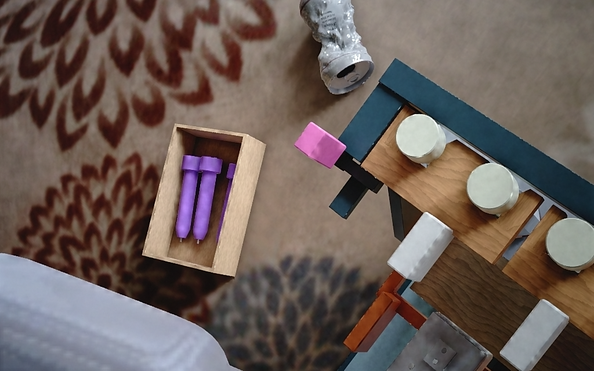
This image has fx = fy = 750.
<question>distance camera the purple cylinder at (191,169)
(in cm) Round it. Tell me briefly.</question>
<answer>Around 84 cm.</answer>
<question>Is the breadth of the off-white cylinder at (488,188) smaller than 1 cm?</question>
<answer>no</answer>
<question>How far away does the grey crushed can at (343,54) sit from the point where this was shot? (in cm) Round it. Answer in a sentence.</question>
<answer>That's 77 cm.</answer>
